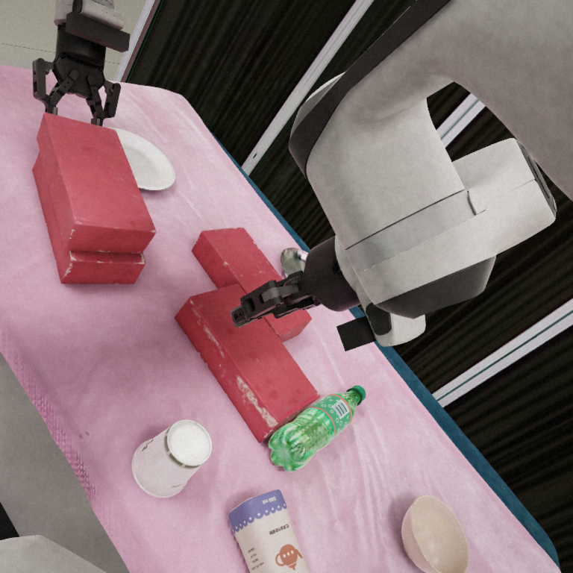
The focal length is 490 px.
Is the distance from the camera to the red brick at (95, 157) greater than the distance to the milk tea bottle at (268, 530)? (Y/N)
Y
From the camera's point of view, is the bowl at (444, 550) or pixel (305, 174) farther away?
the bowl at (444, 550)
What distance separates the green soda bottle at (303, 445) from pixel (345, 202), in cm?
about 45.6cm
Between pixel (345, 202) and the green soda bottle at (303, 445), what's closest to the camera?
pixel (345, 202)
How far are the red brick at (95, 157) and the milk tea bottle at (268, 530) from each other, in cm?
about 59.1cm
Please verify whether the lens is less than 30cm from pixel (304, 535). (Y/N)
N
